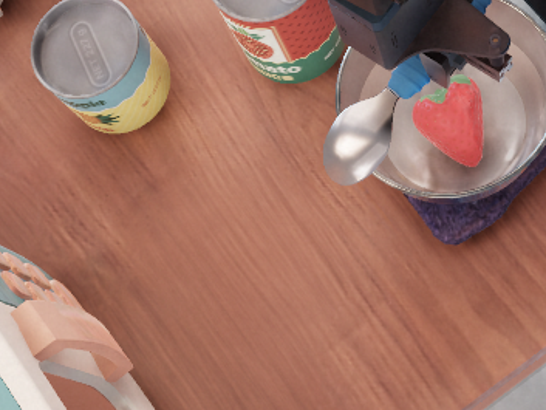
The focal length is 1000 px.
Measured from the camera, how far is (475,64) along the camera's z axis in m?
0.457

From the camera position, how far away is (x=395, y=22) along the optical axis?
1.365ft

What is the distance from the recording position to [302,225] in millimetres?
586

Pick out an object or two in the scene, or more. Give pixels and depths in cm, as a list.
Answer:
- red strawberry (460, 133): 53.3 cm
- spoon (358, 158): 49.2 cm

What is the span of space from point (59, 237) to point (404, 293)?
215mm

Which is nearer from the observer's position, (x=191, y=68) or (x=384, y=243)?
(x=384, y=243)

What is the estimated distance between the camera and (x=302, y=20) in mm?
551

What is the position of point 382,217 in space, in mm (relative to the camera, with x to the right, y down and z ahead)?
(63, 7, 576)

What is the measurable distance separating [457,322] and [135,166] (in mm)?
220

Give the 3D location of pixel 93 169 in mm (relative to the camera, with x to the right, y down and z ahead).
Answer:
(-110, -21, 630)

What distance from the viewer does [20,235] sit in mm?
628

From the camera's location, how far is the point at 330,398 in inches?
21.70

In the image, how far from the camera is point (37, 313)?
0.472 meters

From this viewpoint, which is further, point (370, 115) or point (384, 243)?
point (384, 243)

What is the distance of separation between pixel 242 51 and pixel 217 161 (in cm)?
7.2

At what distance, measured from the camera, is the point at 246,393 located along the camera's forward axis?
1.849ft

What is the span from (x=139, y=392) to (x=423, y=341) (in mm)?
163

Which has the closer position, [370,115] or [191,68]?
[370,115]
